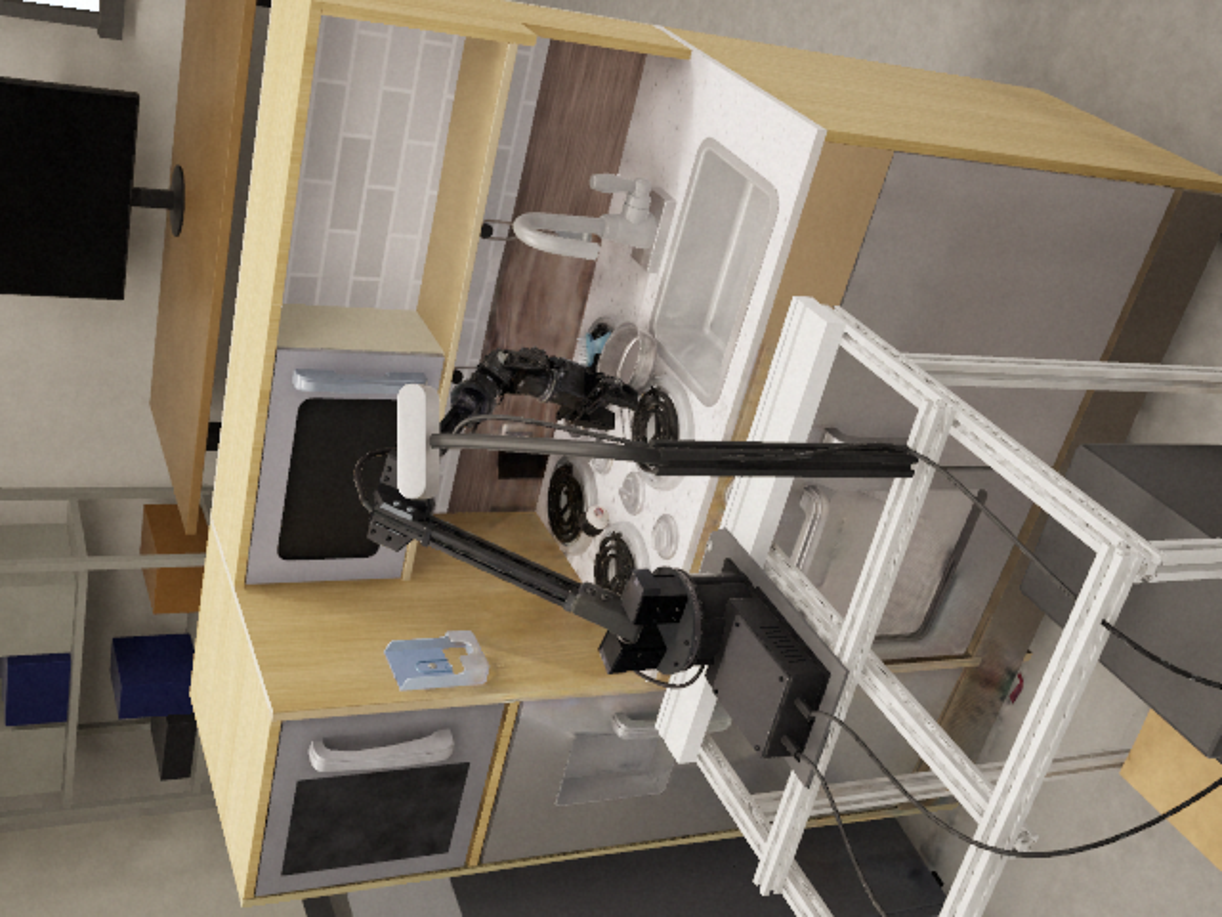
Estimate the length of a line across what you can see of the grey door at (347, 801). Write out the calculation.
Physical span ≈ 25.7 cm
Edges: (267, 808), (482, 790)
Apparent span = √((482 - 267)² + (808 - 790)²) = 216 px
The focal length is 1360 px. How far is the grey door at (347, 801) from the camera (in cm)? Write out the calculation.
Distance from the camera = focal length × physical span / apparent span = 1360 × 25.7 / 216 = 161.8 cm
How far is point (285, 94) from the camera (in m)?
1.39
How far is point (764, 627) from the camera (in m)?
1.20
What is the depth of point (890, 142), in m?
1.38
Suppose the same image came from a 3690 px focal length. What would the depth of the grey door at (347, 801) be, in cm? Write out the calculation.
Distance from the camera = focal length × physical span / apparent span = 3690 × 25.7 / 216 = 439.0 cm
